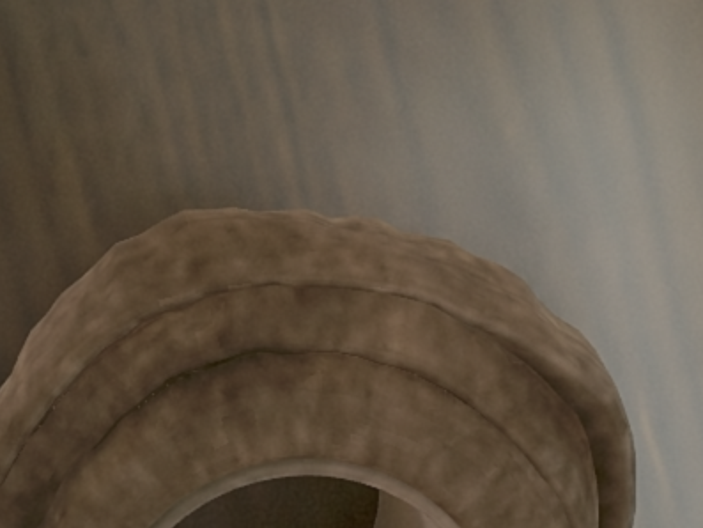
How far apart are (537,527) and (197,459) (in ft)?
0.093

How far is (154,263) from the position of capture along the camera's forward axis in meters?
0.144

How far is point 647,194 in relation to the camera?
8.37 inches

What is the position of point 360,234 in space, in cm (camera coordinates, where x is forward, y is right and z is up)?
(14.9, 0.1, 0.3)

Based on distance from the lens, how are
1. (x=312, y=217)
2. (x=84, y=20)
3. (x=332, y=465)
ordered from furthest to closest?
1. (x=84, y=20)
2. (x=312, y=217)
3. (x=332, y=465)

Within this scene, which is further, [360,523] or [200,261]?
[360,523]

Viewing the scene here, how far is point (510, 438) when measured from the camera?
0.133 meters

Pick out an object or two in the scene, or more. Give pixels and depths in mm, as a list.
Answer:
- brown wrap roll (115, 440): 131 mm

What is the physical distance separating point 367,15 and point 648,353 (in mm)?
57

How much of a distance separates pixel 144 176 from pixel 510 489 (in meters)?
0.088

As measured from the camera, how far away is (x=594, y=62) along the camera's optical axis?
0.211m

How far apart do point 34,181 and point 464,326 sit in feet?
0.270

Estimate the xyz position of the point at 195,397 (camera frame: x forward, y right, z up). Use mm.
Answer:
(131, -13, -11)

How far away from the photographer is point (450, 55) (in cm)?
20.9

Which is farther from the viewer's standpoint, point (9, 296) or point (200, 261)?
point (9, 296)

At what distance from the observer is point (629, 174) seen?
0.696 ft

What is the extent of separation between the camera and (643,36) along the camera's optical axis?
21.2 centimetres

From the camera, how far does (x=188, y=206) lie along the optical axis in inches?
8.12
